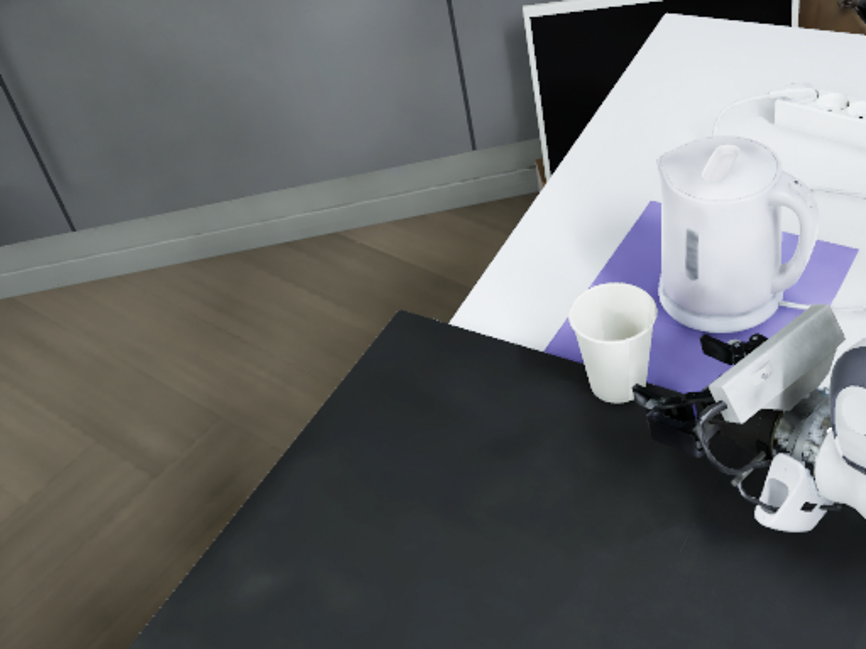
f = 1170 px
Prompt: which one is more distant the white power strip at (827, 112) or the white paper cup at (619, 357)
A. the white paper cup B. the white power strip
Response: B

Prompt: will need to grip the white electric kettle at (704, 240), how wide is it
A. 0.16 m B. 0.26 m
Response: A

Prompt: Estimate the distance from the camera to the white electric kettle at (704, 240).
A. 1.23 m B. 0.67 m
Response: A

